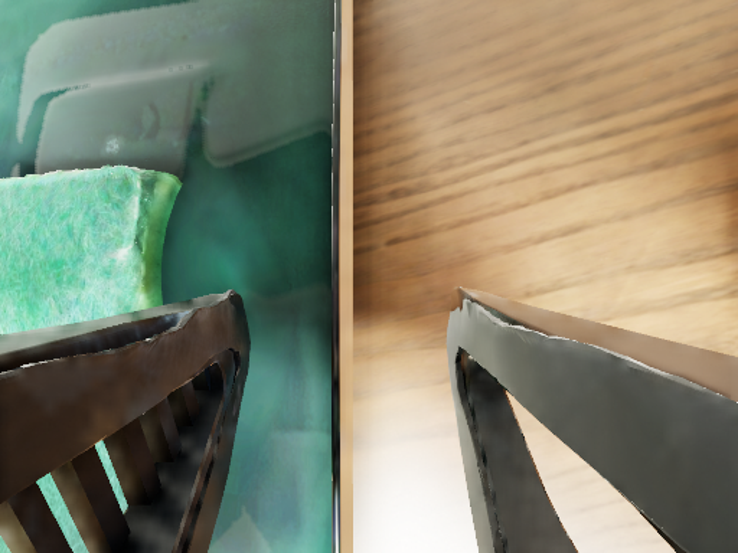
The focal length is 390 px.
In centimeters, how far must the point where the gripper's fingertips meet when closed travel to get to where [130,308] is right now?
7.5

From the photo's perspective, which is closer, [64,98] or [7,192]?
[7,192]

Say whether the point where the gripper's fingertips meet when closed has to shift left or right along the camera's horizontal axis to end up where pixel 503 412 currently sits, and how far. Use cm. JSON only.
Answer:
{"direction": "right", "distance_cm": 2.5}

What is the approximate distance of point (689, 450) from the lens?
0.062ft

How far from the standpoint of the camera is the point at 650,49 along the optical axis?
120 mm

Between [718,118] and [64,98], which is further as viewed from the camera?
[64,98]

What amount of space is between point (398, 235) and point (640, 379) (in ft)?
0.342

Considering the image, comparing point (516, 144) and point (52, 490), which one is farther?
point (516, 144)

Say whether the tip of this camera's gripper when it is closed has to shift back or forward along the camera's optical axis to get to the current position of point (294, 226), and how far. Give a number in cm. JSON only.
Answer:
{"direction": "forward", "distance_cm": 4.7}

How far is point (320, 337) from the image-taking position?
0.116m

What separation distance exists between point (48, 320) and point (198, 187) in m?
0.056

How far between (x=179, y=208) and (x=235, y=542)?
103mm

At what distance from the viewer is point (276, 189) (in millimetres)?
125

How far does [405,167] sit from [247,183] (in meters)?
0.052

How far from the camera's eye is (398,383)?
11.8cm

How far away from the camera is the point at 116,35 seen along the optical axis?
0.476 ft

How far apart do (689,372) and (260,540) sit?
4.76 inches

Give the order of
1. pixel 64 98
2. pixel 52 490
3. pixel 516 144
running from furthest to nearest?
pixel 64 98
pixel 516 144
pixel 52 490

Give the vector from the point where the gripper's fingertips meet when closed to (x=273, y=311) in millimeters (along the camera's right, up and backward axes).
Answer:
(-25, -1, -44)

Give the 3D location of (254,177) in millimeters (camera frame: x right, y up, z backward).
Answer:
(-37, 32, -127)

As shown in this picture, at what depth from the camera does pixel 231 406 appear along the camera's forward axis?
2.59 inches

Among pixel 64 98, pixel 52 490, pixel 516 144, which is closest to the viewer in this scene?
pixel 52 490

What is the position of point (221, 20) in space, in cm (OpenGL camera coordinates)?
(-5.2, 9.1, -13.8)

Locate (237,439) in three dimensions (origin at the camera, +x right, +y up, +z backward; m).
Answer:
(-0.039, -0.049, -0.116)

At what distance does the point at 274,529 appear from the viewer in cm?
11.0

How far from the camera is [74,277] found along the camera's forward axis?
0.108m

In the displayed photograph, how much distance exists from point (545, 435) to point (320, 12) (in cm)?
15.1
